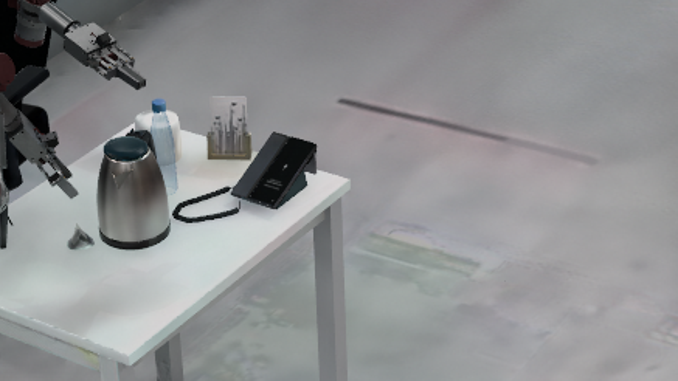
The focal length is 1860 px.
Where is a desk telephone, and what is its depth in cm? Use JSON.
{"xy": [281, 172], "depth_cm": 414.8}
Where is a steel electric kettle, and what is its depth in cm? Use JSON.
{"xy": [121, 197], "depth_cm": 394.2}
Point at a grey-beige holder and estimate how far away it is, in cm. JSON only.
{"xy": [210, 154], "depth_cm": 433.6}
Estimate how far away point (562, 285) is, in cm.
520.1
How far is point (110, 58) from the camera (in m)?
3.97
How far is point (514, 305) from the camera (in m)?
5.12
